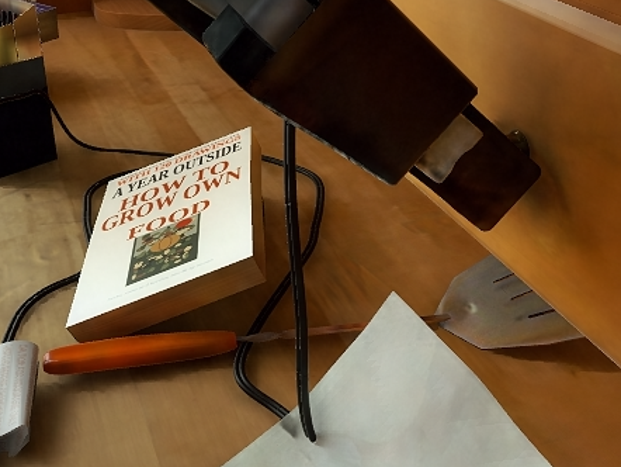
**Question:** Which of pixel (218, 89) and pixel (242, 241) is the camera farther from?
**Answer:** pixel (218, 89)

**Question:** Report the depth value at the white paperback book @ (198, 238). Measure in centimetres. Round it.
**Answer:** approximately 54 cm

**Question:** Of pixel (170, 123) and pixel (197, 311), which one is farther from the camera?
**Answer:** pixel (170, 123)

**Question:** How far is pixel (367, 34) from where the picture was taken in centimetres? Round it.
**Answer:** approximately 16 cm

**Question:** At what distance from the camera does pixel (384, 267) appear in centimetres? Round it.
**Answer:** approximately 58 cm

